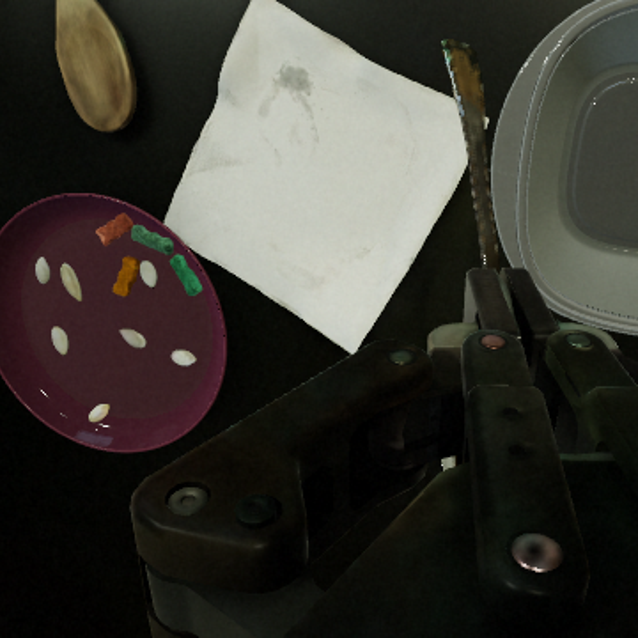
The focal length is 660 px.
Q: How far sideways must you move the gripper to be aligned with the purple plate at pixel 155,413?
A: Left 0.198 meters.
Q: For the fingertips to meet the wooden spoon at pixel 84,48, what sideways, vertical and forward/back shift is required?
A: Left 0.213 meters / up 0.035 meters / forward 0.305 meters.
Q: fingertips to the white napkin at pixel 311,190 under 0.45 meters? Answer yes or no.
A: Yes.
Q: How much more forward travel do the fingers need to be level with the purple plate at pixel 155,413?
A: 0.255 meters.
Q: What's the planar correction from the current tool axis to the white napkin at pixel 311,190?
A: Left 0.072 meters / down 0.046 meters.
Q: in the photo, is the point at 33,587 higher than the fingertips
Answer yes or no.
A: No.
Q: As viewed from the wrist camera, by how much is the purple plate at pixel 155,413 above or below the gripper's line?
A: Down 0.211 meters.
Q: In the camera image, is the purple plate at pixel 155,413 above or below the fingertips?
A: Below.
